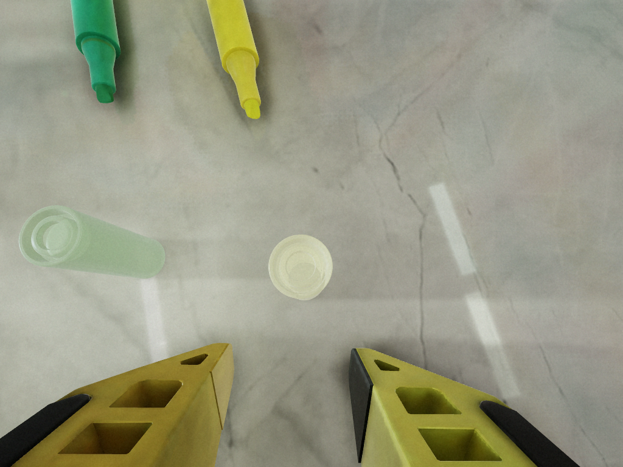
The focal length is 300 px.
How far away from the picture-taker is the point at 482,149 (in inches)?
4.75

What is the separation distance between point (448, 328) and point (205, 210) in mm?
99

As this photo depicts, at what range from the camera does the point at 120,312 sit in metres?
0.11

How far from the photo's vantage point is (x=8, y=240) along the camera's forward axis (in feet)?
0.37

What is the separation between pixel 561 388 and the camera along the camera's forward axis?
101 millimetres

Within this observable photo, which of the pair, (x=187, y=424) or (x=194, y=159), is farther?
(x=194, y=159)

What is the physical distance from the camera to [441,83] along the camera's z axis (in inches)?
5.01

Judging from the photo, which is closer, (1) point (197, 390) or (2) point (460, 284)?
(1) point (197, 390)

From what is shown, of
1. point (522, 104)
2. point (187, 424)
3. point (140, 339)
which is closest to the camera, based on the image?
point (187, 424)

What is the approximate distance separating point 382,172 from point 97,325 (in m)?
0.12

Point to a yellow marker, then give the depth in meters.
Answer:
(244, 50), 0.116 meters

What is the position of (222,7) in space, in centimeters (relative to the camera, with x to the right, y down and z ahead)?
(-3.5, -8.8, 11.7)

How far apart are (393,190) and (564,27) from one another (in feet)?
0.37

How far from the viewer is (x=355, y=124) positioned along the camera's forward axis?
0.403 feet

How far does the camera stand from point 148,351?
0.10m

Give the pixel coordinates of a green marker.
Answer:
(103, 36)

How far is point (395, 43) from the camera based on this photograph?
13.2 cm

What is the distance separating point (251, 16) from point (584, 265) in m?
0.17

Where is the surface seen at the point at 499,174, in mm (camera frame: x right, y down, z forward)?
(74, -23, 118)
